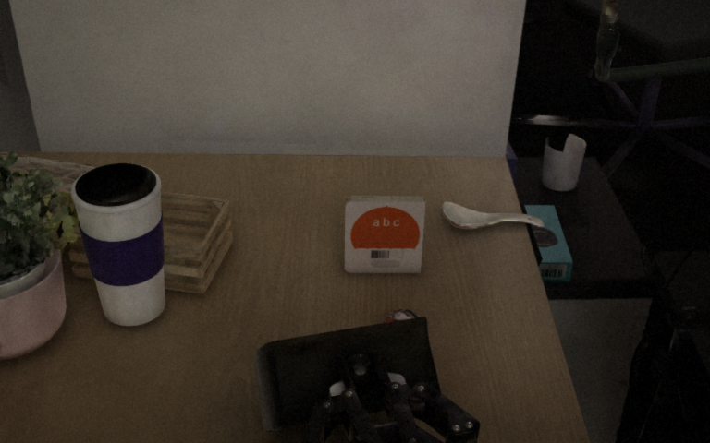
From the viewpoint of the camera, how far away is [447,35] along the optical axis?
1.276 metres

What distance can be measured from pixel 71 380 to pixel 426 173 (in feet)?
1.861

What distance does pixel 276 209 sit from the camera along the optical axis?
1.182 meters

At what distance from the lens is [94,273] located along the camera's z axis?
947 millimetres

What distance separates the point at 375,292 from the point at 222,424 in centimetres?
25.6

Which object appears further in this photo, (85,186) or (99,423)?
(85,186)

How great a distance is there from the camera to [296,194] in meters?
1.212

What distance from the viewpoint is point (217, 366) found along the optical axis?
0.933 m

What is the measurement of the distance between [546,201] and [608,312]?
0.245 m

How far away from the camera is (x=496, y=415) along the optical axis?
88.3 cm

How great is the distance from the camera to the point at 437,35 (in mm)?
1277

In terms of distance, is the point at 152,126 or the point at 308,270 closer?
the point at 308,270

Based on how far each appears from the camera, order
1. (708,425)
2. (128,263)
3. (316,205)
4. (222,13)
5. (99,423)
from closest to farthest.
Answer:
(99,423), (128,263), (316,205), (222,13), (708,425)

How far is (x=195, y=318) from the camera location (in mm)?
996

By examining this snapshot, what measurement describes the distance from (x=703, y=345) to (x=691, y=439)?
314 mm

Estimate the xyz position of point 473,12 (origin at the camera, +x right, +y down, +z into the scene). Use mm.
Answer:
(165, -290, 1255)

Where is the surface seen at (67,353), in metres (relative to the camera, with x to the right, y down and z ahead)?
(-0.301, 0.138, 0.946)

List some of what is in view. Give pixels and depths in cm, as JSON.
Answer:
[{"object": "wooden crate", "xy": [195, 248], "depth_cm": 100.3}, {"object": "white spoon", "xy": [469, 221], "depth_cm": 115.8}, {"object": "broken white mug", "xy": [556, 177], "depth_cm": 162.3}, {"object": "book", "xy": [369, 220], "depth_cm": 102.7}, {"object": "white tumbler", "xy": [139, 291], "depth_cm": 95.5}]
